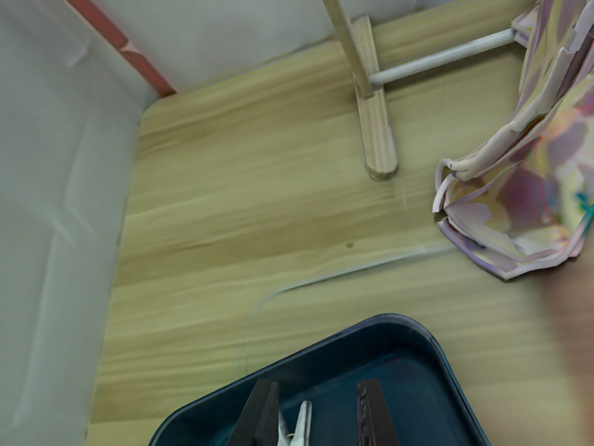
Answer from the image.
offset from gripper axis to the yellow purple patterned towel near x=551, y=138: Right 19.6 cm, up 15.0 cm.
offset from gripper axis to the wooden drying rack near x=380, y=143: Right 5.4 cm, up 15.4 cm.
offset from gripper axis to the spot at x=234, y=414: Left 7.6 cm, down 8.3 cm.
